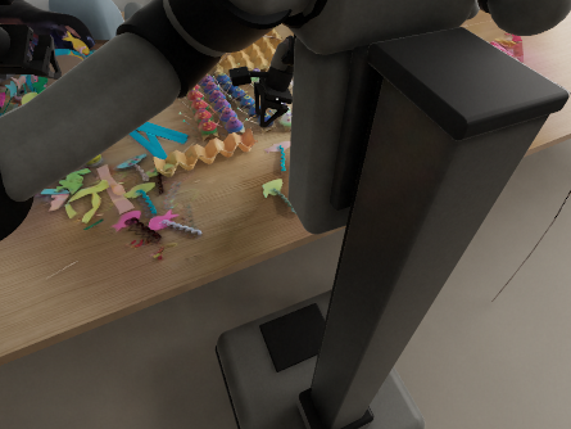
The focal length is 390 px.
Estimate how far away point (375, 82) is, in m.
0.377
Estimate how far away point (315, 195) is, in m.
0.503
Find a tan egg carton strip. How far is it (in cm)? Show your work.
Pixel: (209, 152)
Opposite edges: (156, 168), (253, 138)
Span in pixels = √((253 - 156)² + (168 - 138)²) = 102 px
Real span ≈ 24.2 cm
Distance from the camera = focal length × real span / span in pixels = 390 × 24.2 / 102 = 92.5 cm
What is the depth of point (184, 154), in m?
0.917
